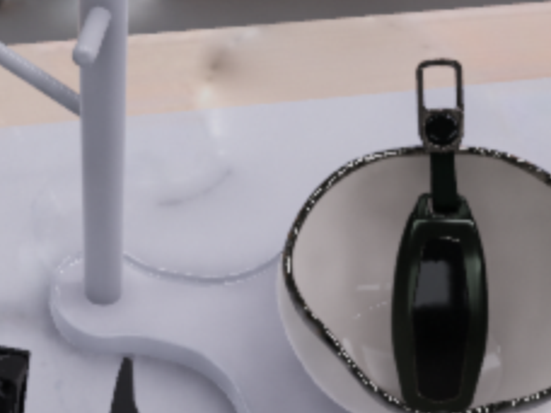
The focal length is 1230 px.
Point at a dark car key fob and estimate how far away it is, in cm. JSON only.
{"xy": [445, 295], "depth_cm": 53.8}
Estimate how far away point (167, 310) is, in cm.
59.7
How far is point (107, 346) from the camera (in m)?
0.589
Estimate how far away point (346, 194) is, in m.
0.572
